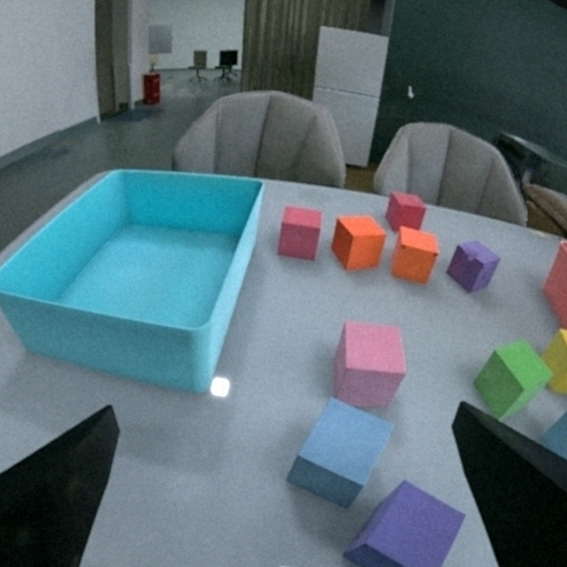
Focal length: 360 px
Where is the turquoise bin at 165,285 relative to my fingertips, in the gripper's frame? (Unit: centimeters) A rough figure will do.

Left 15 centimetres; down 10 centimetres; forward 37 centimetres

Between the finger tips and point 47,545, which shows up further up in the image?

The finger tips

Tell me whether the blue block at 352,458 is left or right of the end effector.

Right

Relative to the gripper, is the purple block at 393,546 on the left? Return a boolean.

False

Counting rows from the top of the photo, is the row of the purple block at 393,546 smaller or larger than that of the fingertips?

Larger

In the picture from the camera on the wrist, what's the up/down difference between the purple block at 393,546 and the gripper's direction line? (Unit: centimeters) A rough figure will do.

Down 16 centimetres

